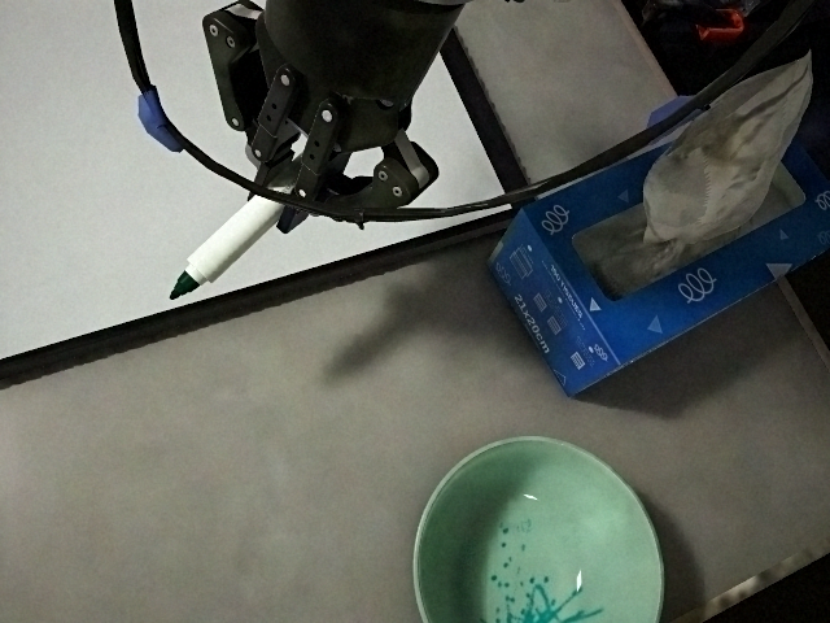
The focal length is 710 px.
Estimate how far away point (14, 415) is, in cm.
46.2
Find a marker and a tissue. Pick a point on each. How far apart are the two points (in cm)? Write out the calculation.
Marker: pixel (226, 242), depth ≈ 38.6 cm
Tissue: pixel (706, 188), depth ≈ 44.5 cm
Gap across the image ≈ 28.6 cm
Depth gap = 44.5 − 38.6 = 5.9 cm
Straight-line distance = √(gap across the image² + depth gap²) = √(28.6² + 5.9²) = 29.2 cm
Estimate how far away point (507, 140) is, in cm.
59.6
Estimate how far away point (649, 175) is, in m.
0.439
